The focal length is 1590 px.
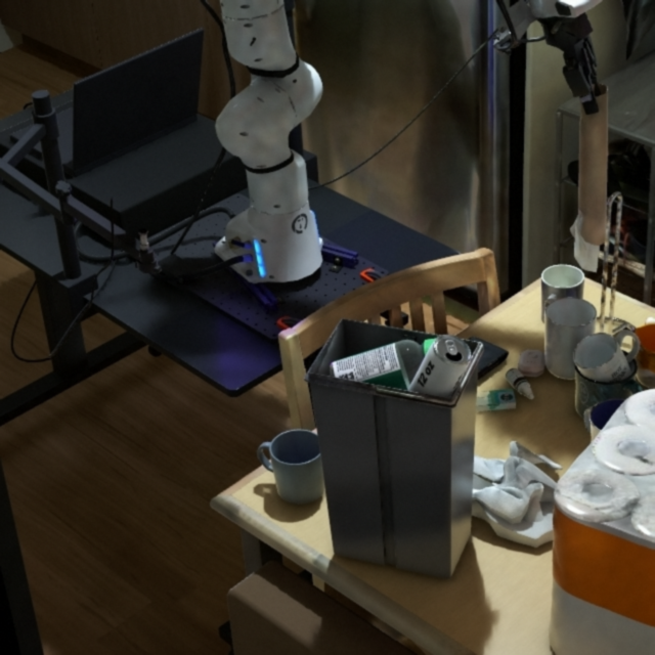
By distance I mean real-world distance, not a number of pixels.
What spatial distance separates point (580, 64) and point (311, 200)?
98.2cm

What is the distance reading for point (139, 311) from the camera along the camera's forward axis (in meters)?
3.025

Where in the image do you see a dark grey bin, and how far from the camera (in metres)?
(402,480), 2.306 metres

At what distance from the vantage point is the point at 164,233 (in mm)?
3154

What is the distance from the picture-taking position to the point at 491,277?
296.7 centimetres

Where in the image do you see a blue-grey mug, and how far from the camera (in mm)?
(301, 459), 2599 mm

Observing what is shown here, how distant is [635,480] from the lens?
2.117m

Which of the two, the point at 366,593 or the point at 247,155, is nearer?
the point at 366,593

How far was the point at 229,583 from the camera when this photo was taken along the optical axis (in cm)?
351.8

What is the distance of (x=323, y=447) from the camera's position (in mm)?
2324

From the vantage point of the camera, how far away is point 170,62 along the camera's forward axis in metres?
3.271

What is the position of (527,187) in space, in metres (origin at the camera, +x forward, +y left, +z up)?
(4.051, -0.510, 0.356)

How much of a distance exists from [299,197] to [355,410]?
0.779 metres

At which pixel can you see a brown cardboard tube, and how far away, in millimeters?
(596,129), 2536 millimeters

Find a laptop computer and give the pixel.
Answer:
(110, 121)

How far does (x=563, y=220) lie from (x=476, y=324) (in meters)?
1.371

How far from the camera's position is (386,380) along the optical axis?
2.252 metres

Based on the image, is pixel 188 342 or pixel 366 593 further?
pixel 188 342

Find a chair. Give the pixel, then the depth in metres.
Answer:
(320, 323), 2.810 metres

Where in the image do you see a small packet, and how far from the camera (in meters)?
(491,401), 2.720 meters

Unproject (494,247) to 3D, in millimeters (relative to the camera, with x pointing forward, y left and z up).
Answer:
(4060, -428, 205)

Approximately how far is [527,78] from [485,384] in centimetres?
131.6
